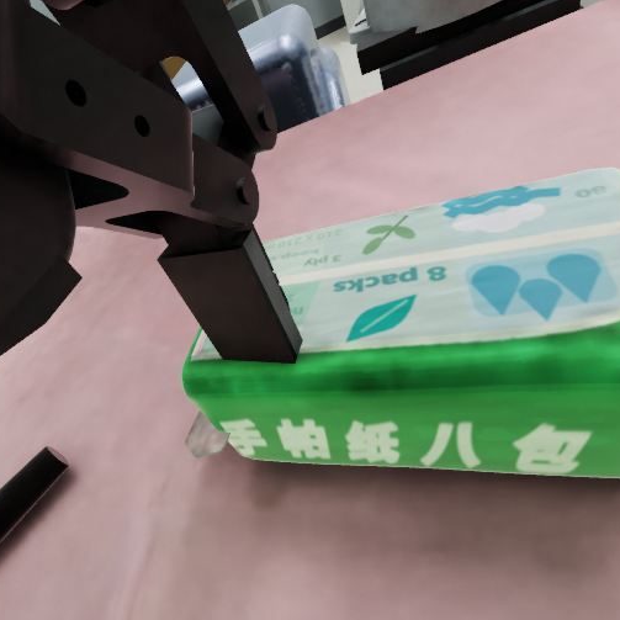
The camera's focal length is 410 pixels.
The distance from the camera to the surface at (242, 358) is 0.106 meters.
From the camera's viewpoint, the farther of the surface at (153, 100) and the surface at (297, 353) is the surface at (297, 353).
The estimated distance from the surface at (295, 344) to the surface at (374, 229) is 0.047 meters.
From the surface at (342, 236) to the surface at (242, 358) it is 0.050 meters.
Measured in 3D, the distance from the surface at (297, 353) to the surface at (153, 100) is 0.064 meters.
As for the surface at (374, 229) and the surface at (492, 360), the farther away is the surface at (374, 229).
